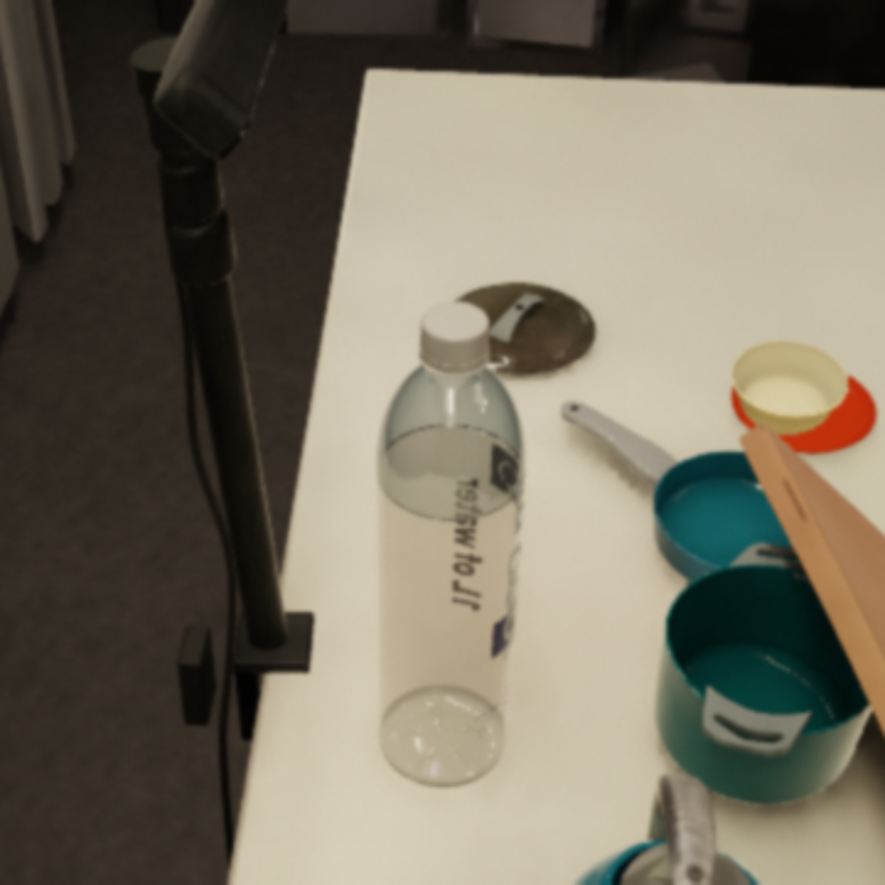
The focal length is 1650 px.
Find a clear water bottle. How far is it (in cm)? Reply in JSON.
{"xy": [428, 549], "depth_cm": 79.2}
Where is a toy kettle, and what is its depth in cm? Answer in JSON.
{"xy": [692, 807], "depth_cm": 74.8}
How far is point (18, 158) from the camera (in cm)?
248.0
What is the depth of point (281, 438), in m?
2.338
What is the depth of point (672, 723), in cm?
90.4
